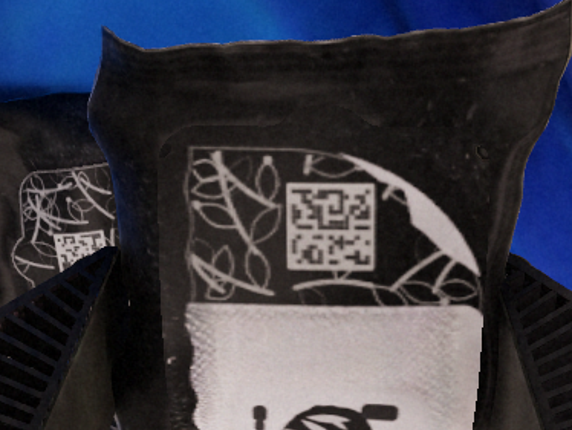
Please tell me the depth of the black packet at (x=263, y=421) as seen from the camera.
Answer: 15.0 cm
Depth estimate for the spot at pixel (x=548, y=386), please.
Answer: 12.5 cm
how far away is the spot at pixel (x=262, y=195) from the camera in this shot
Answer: 13.2 cm
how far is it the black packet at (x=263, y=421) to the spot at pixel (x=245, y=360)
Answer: 1.6 cm
